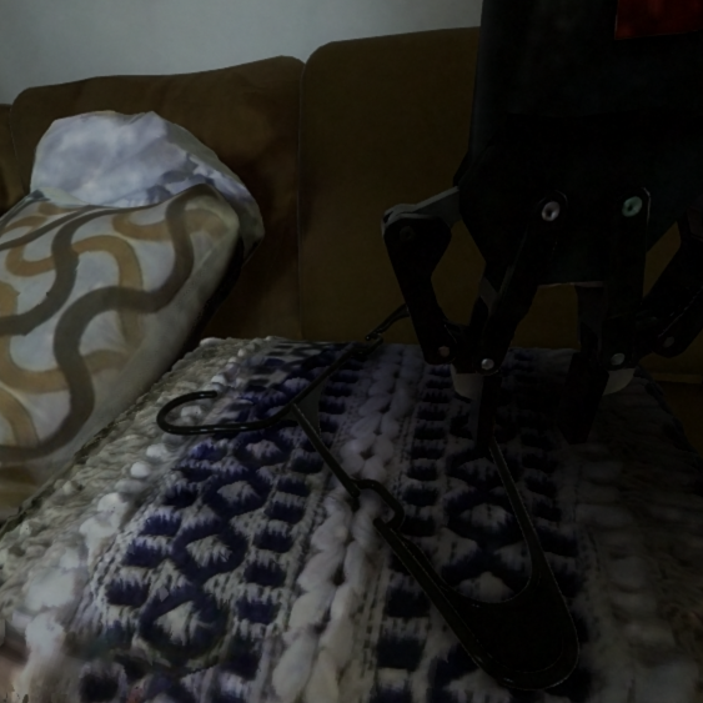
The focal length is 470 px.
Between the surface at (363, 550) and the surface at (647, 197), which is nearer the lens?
The surface at (647, 197).
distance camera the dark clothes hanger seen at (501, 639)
~6.8 inches.
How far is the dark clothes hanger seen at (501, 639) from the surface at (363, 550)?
~3.1 inches.
